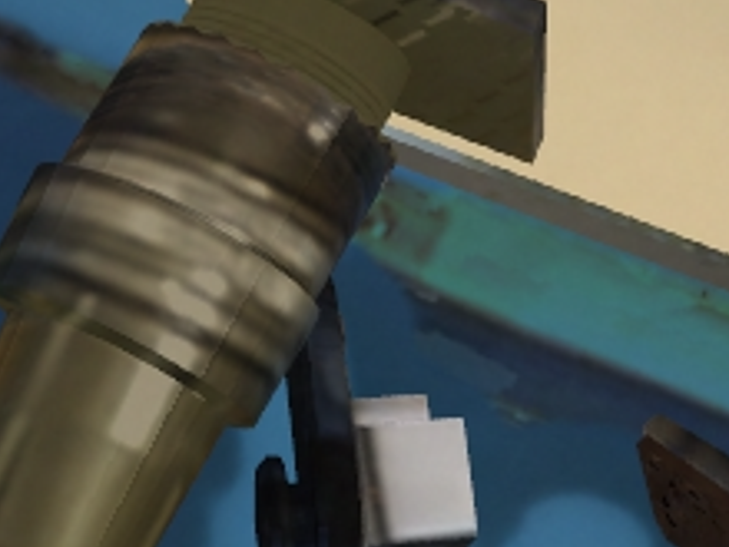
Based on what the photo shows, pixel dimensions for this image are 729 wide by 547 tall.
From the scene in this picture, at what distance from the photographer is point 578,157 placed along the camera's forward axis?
40.5 centimetres

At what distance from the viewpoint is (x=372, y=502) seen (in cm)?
41.0

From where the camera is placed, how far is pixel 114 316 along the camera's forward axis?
0.35m

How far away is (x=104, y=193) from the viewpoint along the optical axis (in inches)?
14.04

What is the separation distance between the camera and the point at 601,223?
16.79 inches

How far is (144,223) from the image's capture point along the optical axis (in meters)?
0.35

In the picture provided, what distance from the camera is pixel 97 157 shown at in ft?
1.19

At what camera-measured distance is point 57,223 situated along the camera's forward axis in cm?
35.8

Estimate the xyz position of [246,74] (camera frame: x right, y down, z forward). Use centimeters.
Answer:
(-1.6, -2.7, 36.1)

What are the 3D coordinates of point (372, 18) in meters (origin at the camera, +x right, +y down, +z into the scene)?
(0.001, -0.036, 0.368)

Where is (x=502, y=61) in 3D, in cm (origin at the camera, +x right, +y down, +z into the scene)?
(1.9, -2.9, 36.3)

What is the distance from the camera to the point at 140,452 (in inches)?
14.03
